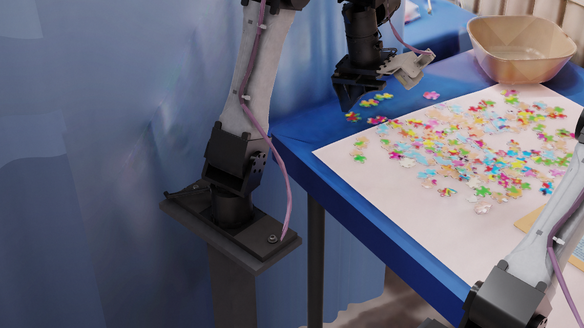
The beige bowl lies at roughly 1.66 m from the camera.
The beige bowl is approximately 0.20 m in width.
